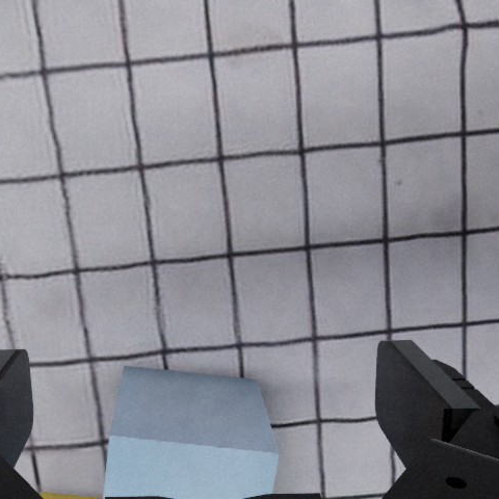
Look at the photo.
How far am I from the spot at pixel (181, 430), measured at the fingertips? Answer: 11.1 centimetres
How far am I from the spot at pixel (409, 89), measured at the fingertips? Answer: 19.7 centimetres
How far am I from the spot at pixel (317, 150), measured at the fingertips? Answer: 16.9 centimetres
